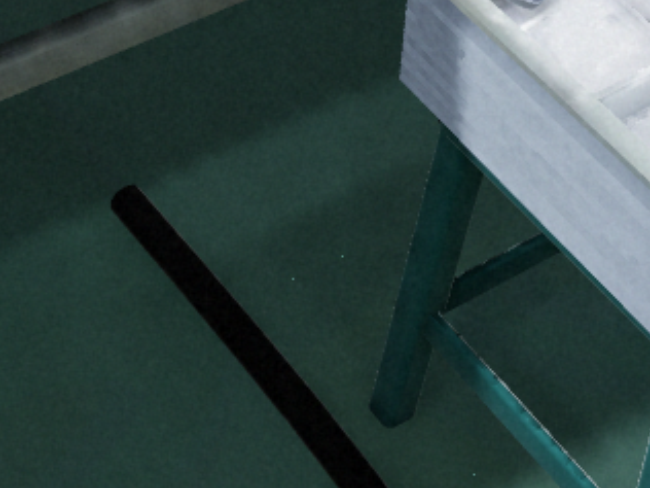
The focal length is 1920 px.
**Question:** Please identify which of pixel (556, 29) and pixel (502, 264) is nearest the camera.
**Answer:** pixel (556, 29)

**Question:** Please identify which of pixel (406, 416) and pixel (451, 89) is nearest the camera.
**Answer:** pixel (451, 89)

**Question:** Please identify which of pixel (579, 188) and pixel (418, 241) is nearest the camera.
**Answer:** pixel (579, 188)

